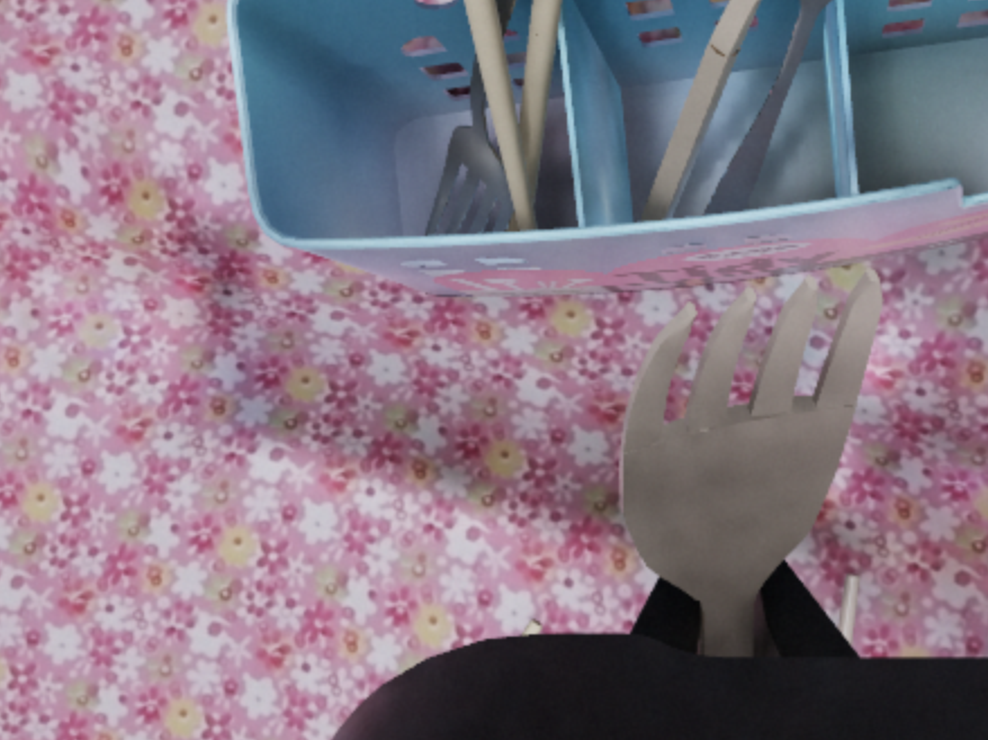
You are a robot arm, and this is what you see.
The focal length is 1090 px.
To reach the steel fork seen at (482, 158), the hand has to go left.
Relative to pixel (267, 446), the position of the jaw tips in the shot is lower.
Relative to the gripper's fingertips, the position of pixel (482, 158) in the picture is higher.
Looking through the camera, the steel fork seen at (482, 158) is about 29.7cm away.
